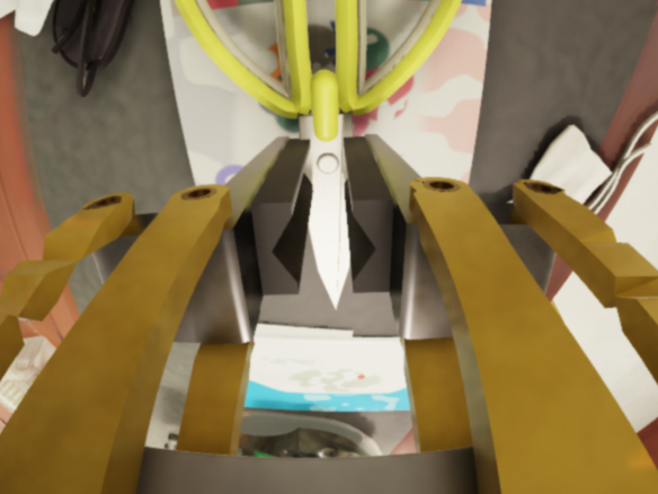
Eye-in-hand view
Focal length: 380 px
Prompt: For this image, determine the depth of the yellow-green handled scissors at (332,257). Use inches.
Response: It's 6in away.

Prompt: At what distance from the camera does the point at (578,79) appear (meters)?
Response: I'd say 0.14m.

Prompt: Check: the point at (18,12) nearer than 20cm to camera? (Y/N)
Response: Y

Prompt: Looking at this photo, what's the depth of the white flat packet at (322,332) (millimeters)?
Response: 245mm, roughly.

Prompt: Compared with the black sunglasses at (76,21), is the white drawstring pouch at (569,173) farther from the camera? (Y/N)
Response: Y

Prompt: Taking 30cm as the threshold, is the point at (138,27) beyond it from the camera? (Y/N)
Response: N

